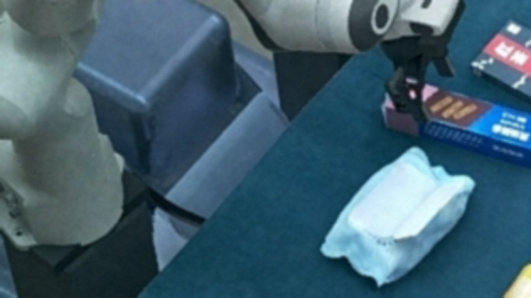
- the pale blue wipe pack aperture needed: 0.12 m
